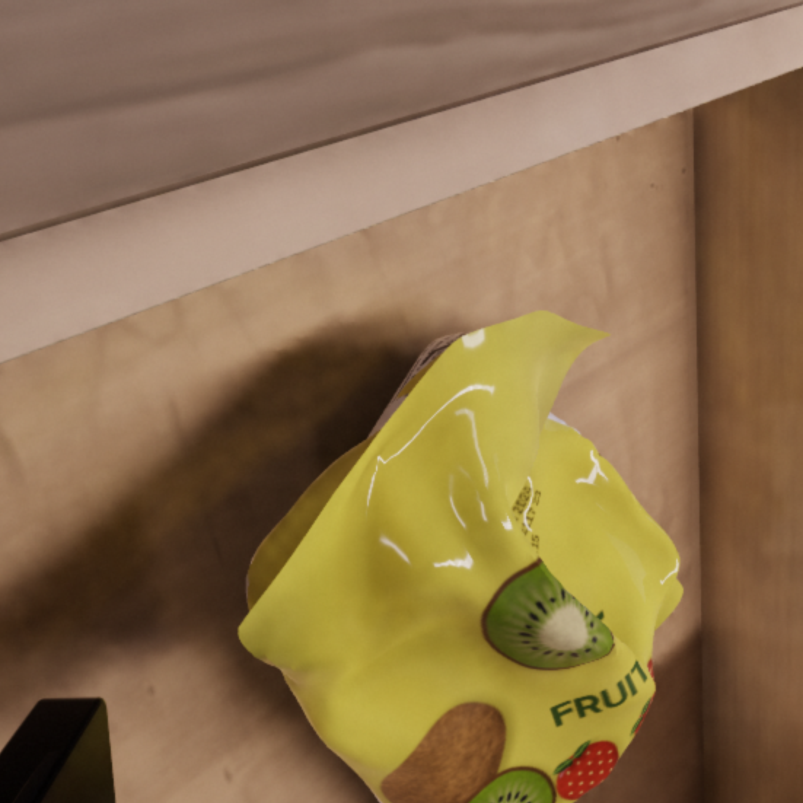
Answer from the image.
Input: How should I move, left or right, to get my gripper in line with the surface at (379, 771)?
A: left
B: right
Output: A
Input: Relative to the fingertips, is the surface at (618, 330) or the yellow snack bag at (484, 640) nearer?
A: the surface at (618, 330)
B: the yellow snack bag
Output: B
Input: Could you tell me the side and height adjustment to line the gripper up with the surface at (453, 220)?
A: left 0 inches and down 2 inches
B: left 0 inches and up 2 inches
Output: B
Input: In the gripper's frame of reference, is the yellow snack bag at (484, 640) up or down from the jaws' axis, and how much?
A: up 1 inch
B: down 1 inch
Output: B
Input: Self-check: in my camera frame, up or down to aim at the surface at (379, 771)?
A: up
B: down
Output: B
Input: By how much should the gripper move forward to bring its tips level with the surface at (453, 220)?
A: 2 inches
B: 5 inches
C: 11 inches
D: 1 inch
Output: B
